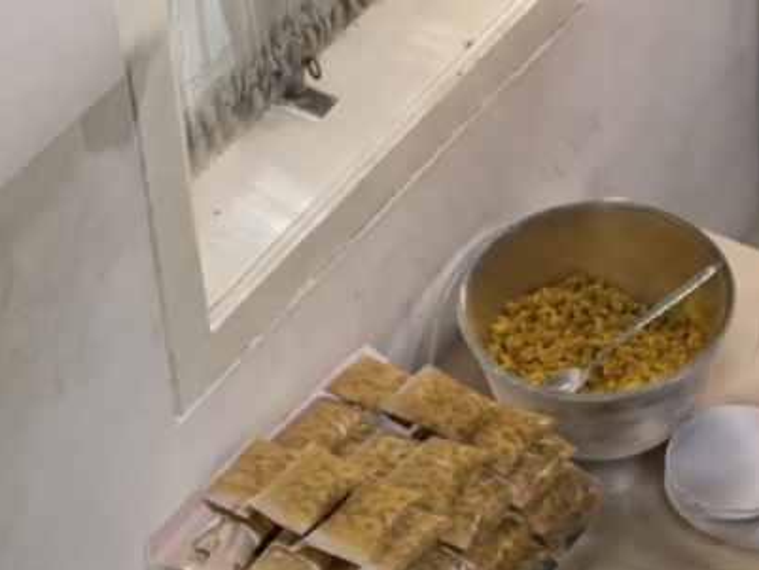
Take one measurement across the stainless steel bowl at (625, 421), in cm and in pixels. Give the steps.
Real size ≈ 20.6 cm
Edge pixels: (495, 236), (703, 393)
Apparent size = √((703 − 495)² + (393 − 236)²) = 261 px
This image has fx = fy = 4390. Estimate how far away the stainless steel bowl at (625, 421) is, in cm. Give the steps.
Distance = focal length × real size ÷ apparent size = 4390 × 20.6 ÷ 261 = 346.5 cm
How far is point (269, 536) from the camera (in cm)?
318.2
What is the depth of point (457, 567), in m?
3.154
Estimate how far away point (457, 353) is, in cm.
344.3
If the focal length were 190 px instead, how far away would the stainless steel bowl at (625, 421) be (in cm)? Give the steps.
Distance = focal length × real size ÷ apparent size = 190 × 20.6 ÷ 261 = 15.0 cm
